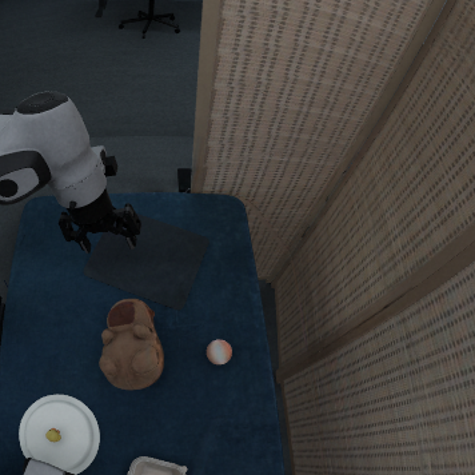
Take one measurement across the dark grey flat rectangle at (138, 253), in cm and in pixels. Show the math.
Real span ≈ 29.2 cm
Edges: (100, 239), (195, 275)
Span in pixels = √((195 − 100)² + (275 − 239)²) = 102 px
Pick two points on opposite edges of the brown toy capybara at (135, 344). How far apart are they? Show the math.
Real span ≈ 12.8 cm
Edges: (104, 344), (161, 344)
Span in pixels = 161 − 104 = 57 px
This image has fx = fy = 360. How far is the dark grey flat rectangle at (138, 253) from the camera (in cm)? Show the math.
Depth = focal length × real span ÷ span in pixels = 360 × 29.2 ÷ 102 = 103.1 cm
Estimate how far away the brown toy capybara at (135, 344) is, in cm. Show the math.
Depth = focal length × real span ÷ span in pixels = 360 × 12.8 ÷ 57 = 80.8 cm
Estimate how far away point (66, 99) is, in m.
0.41
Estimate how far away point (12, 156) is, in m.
0.41
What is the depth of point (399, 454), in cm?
70.3
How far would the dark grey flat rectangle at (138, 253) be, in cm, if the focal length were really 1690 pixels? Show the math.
Depth = focal length × real span ÷ span in pixels = 1690 × 29.2 ÷ 102 = 483.8 cm
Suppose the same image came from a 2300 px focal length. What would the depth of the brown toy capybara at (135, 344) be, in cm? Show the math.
Depth = focal length × real span ÷ span in pixels = 2300 × 12.8 ÷ 57 = 516.5 cm
